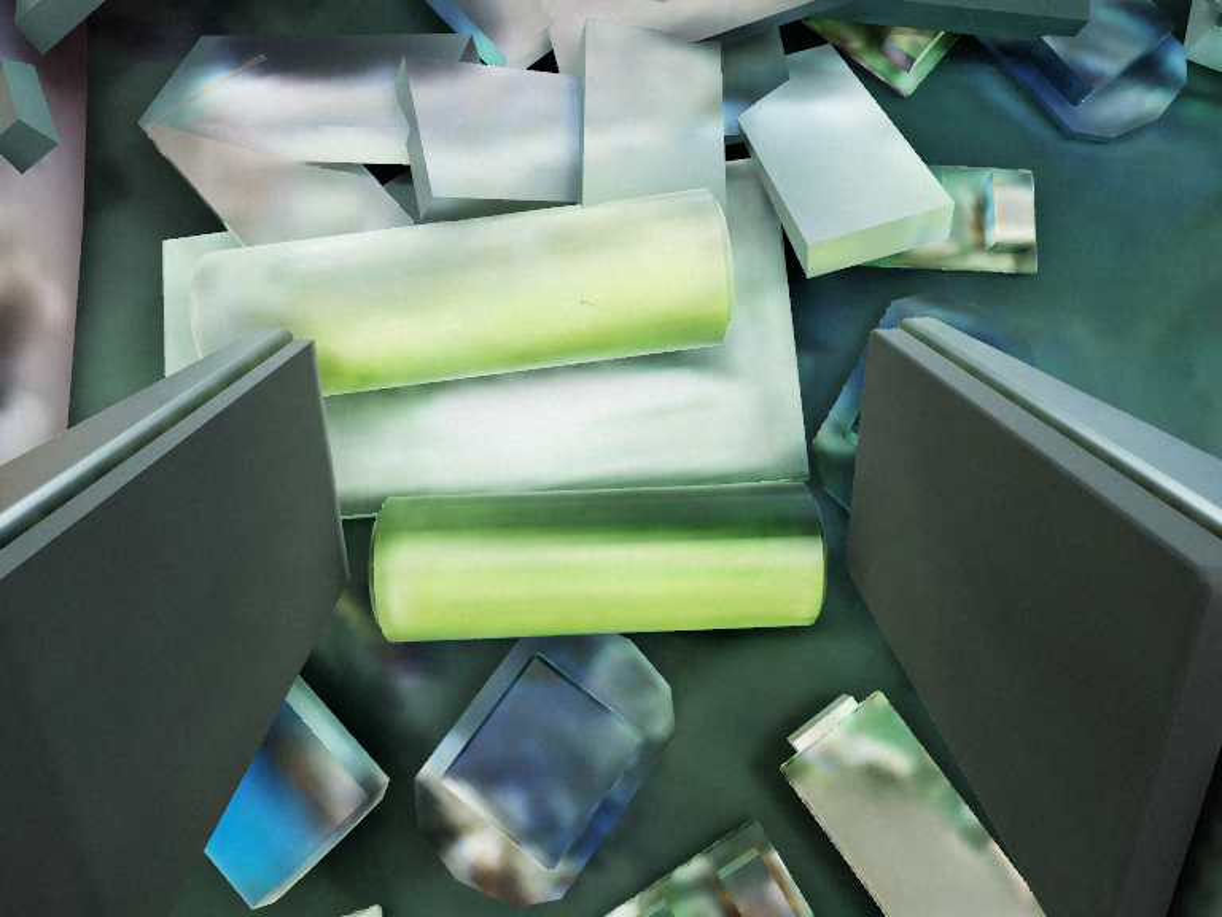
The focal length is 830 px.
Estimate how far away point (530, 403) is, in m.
0.104
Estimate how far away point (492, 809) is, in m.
0.093
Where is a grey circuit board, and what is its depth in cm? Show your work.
Position in the image: (910, 873)
Edge pixels: (854, 872), (957, 794)
Span in pixels = sqrt((957 - 854)^2 + (872 - 794)^2) = 129 px
True span ≈ 1.5 cm
Depth = focal length * true span / span in pixels = 830 * 1.5 / 129 = 9.7 cm
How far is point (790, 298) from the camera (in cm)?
11.1
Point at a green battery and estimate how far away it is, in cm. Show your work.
Position in the image: (630, 540)
Edge pixels: (369, 570), (827, 553)
Span in pixels = sqrt((827 - 369)^2 + (570 - 553)^2) = 458 px
True span ≈ 4.9 cm
Depth = focal length * true span / span in pixels = 830 * 4.9 / 458 = 8.9 cm
